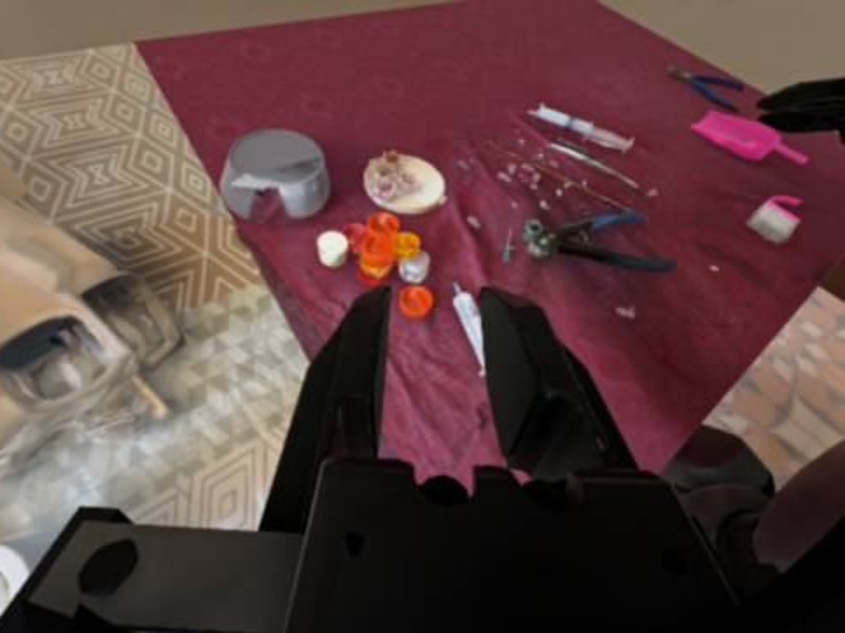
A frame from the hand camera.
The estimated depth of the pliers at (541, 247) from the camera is thirty-five centimetres.
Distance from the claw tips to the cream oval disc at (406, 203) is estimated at thirty centimetres.
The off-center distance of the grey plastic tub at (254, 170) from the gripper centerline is sixteen centimetres left.
